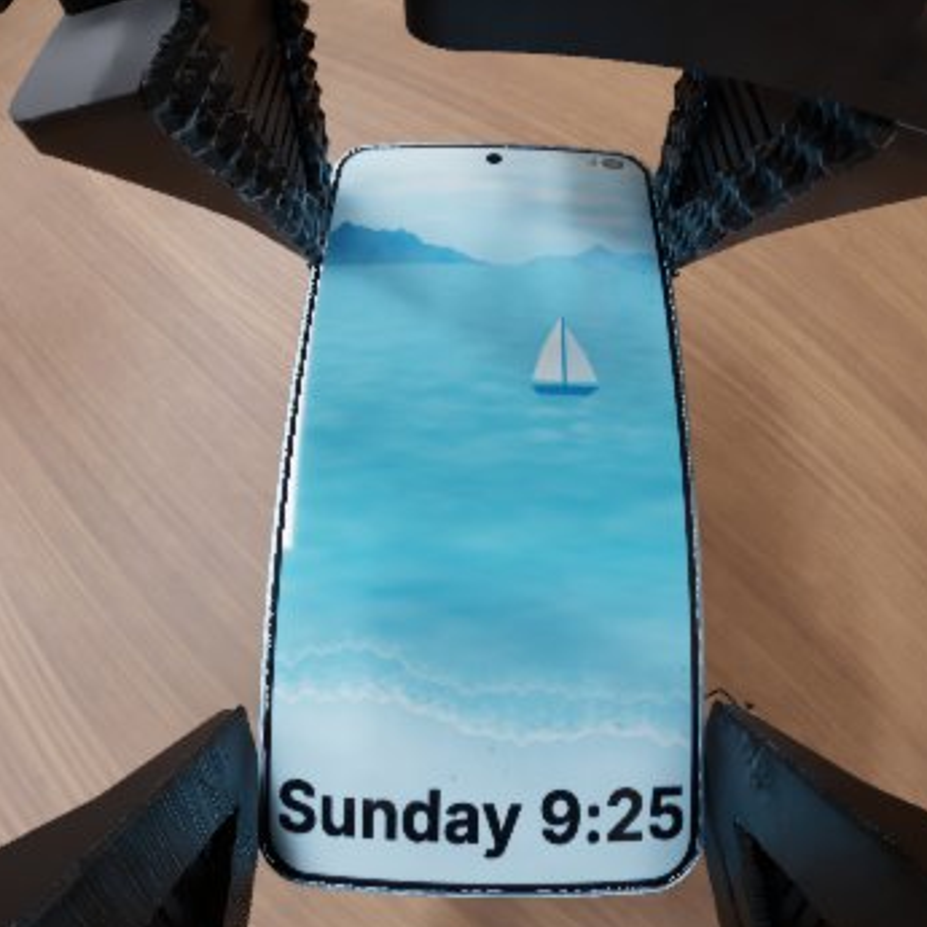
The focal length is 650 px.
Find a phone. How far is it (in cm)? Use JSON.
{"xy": [452, 313], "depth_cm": 11.3}
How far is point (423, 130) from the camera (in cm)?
24.2
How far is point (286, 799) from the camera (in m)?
0.091
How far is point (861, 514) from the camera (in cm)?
20.2
